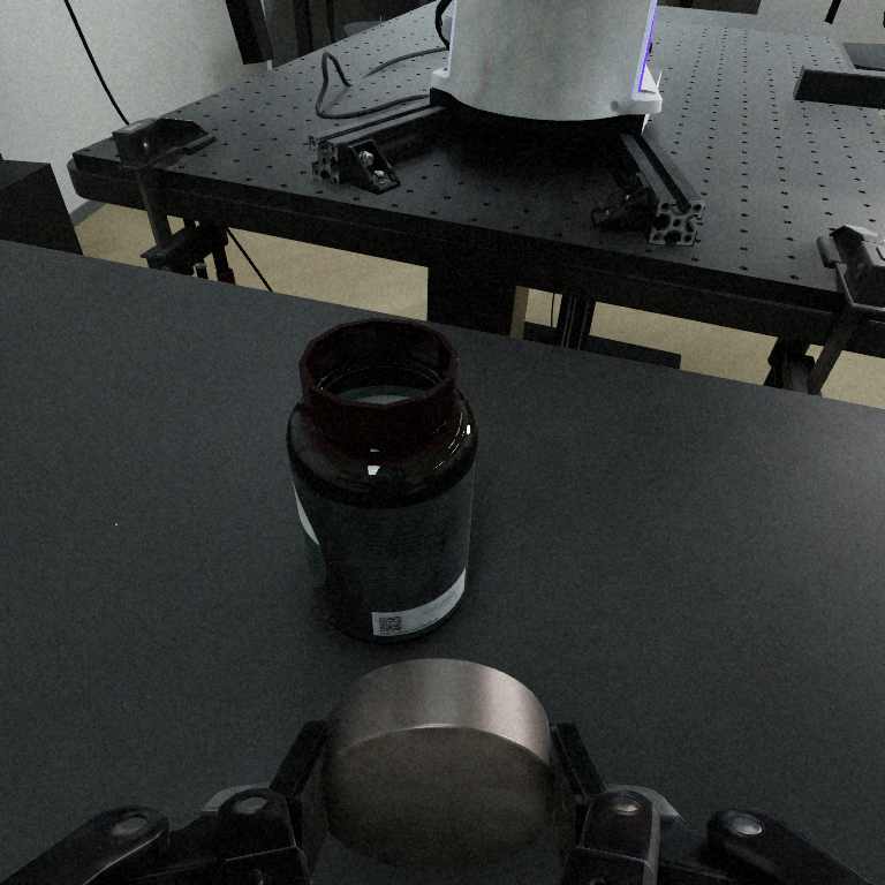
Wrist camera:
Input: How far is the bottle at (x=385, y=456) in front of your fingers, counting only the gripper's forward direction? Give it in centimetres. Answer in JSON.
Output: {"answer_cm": 3.0}
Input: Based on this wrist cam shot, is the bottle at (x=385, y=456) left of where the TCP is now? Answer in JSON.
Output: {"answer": true}
